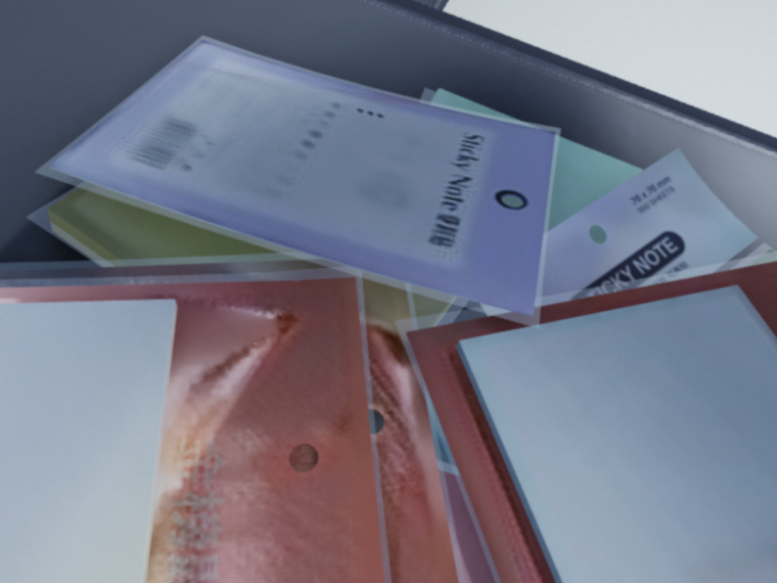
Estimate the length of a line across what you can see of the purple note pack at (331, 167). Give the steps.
Real span ≈ 12.7 cm
Opposite edges: (116, 106), (547, 228)
Span in pixels = √((547 − 116)² + (228 − 106)²) = 448 px
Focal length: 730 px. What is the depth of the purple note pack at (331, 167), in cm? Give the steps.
Distance = focal length × real span / span in pixels = 730 × 12.7 / 448 = 20.7 cm
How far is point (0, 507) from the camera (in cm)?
13.0
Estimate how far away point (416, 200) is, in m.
0.200
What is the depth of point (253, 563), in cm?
13.0
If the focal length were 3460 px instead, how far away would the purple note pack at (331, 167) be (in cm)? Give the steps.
Distance = focal length × real span / span in pixels = 3460 × 12.7 / 448 = 98.1 cm
